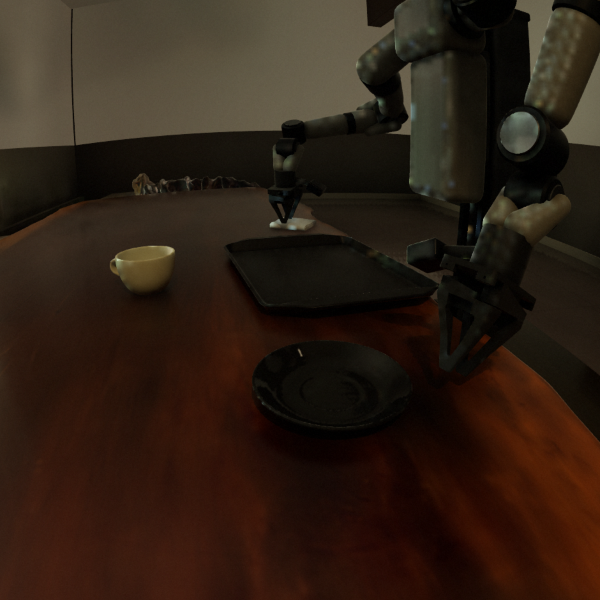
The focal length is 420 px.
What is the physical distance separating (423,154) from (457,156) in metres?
0.096

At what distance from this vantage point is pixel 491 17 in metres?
0.516

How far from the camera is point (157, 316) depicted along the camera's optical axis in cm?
58.1

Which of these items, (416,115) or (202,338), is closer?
(202,338)

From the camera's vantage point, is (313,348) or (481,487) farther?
(313,348)

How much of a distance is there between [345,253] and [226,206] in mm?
846

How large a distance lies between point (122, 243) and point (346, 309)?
69.7 centimetres

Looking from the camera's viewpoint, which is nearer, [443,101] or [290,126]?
[443,101]

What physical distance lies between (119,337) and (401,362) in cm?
35.7

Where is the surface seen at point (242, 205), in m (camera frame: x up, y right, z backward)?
(0.378, -0.227, -1.631)

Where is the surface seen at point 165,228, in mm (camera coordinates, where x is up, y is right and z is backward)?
(218, -403, -1207)

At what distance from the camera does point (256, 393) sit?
368 millimetres

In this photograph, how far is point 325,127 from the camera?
3.541 feet

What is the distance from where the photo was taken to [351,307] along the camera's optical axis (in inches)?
24.58

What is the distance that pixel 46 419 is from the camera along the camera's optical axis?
0.340 meters

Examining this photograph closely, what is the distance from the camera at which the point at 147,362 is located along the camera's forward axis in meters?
0.456

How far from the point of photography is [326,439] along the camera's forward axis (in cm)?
34.3
